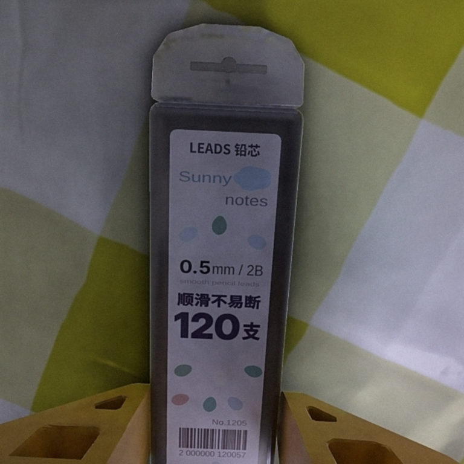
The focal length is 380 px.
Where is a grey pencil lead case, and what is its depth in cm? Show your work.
Position in the image: (203, 319)
Edge pixels: (149, 243), (292, 246)
Size in the image = sqrt((292 - 149)^2 + (246 - 243)^2) = 143 px
Actual size ≈ 2.9 cm
Depth = focal length * actual size / size in the image = 380 * 2.9 / 143 = 7.7 cm
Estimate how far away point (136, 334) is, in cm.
9.6
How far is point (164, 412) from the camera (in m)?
0.087
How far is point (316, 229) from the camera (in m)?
0.090
